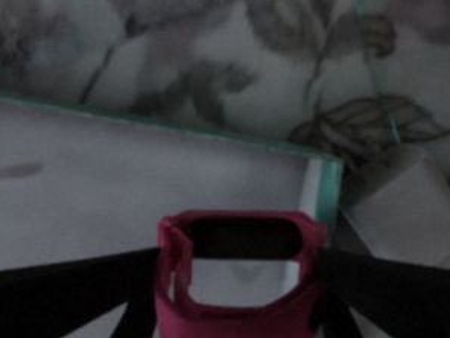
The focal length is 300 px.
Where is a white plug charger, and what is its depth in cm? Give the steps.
Location: (400, 180)
Opposite edges: (356, 230), (440, 173)
Apparent size = sqrt((440 - 356)^2 + (230 - 173)^2) = 102 px
Physical size ≈ 4.1 cm
Depth = focal length * physical size / apparent size = 300 * 4.1 / 102 = 12.1 cm
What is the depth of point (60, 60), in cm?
13.5
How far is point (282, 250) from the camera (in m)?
0.10
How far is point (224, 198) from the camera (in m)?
0.14
